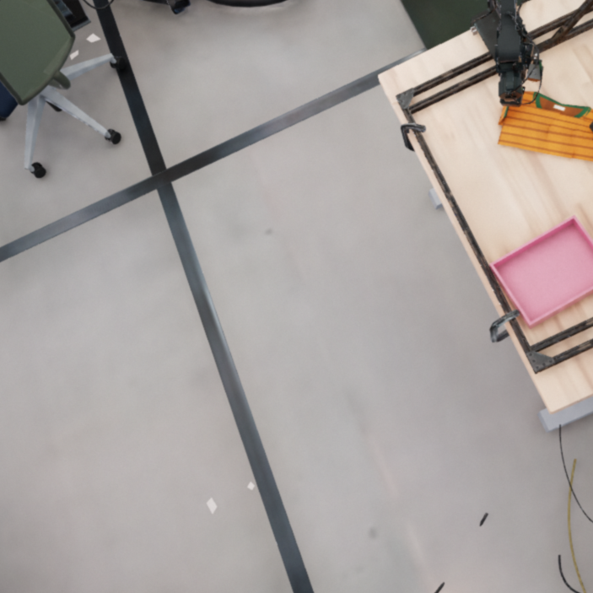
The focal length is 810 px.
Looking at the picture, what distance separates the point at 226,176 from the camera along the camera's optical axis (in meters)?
3.649

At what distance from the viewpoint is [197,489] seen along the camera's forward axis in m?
3.219

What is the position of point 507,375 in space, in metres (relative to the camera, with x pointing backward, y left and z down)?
(-3.033, -0.799, 0.300)

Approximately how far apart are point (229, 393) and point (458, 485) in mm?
989

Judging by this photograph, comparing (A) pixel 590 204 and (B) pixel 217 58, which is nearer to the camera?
(A) pixel 590 204

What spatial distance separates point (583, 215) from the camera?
2335mm

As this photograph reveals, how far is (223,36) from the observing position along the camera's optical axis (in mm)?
3899

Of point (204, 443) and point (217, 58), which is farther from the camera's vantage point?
point (217, 58)

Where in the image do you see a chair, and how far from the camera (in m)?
(35, 41), 3.172 m

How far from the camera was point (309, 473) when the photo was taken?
3.118m

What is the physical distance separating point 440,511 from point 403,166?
1429 mm

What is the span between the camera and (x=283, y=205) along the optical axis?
3.527 metres

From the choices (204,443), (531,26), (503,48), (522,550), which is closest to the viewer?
(503,48)

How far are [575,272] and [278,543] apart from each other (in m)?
1.540

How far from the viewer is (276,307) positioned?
3382mm

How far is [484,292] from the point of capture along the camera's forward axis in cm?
316.2

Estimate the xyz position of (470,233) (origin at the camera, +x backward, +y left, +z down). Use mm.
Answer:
(-2391, -514, -187)

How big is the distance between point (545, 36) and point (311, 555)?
198.5cm

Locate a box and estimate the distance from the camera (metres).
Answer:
[547, 262], 2.313 metres
